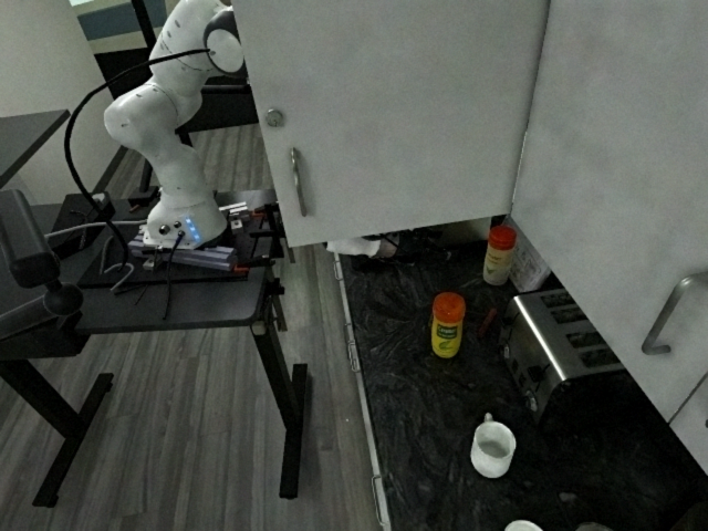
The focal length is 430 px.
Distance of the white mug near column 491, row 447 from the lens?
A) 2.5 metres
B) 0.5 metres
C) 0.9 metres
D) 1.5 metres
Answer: C
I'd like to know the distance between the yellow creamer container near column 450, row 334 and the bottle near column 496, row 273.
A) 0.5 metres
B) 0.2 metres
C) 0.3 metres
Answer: C
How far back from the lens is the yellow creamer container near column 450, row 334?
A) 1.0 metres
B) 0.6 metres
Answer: A
